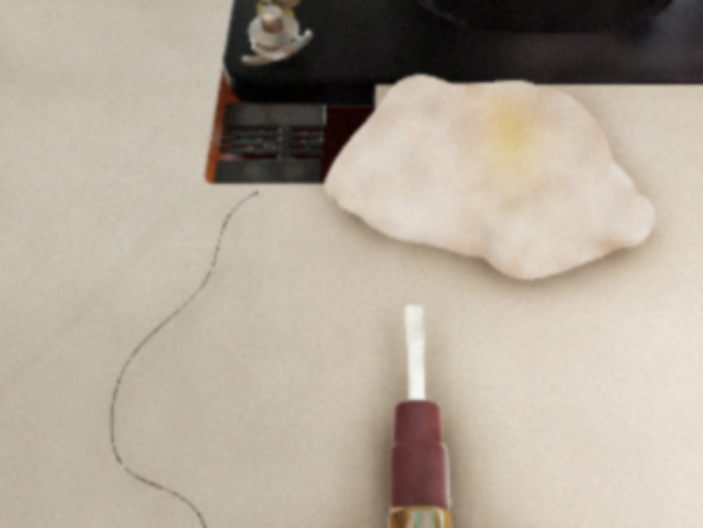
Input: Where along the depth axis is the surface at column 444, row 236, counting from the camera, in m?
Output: 0.146
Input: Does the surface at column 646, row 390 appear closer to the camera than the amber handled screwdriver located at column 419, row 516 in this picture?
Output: Nope.
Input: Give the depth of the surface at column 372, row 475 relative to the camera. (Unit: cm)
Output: 12.3
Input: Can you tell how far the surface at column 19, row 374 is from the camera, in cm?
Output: 13.8
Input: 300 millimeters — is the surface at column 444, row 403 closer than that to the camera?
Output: Yep.
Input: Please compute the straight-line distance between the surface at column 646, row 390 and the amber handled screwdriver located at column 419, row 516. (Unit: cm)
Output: 5.7
